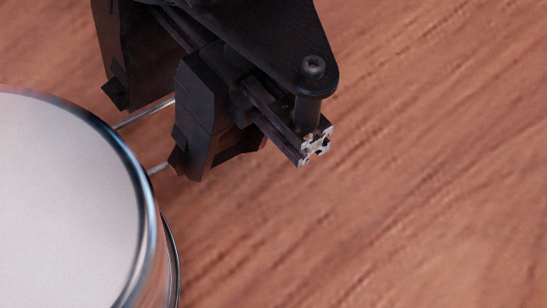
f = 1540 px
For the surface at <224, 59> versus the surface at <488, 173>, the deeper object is the surface at <488, 173>.
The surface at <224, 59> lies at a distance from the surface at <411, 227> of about 8.3 centimeters.
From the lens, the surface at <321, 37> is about 35.6 centimeters away.
